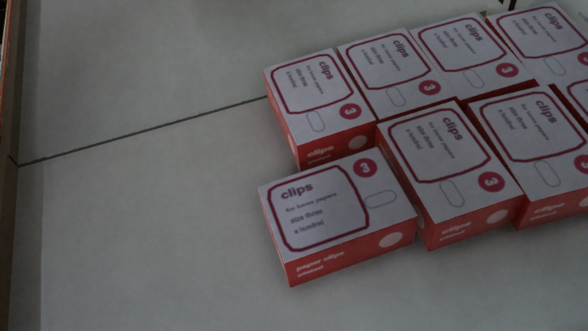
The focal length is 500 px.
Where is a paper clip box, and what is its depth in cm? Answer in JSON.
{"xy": [426, 151], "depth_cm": 20.8}
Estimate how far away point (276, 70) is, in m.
0.25
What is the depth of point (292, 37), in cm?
29.8
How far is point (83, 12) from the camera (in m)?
0.34
